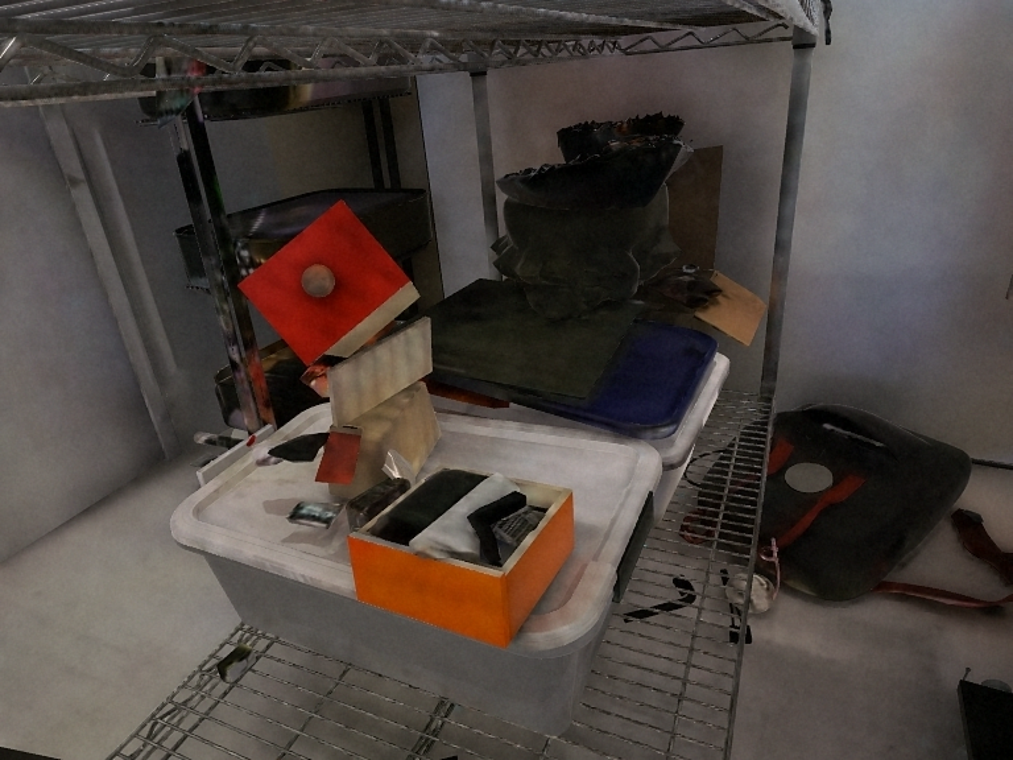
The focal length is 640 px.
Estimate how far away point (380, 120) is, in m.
1.31
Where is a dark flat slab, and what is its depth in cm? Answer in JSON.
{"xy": [503, 359], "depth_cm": 79.8}
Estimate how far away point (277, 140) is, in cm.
142.8
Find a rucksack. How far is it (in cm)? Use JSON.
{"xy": [850, 465], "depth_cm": 96.5}
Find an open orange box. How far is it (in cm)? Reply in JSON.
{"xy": [509, 587], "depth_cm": 44.8}
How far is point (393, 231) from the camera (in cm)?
118.1
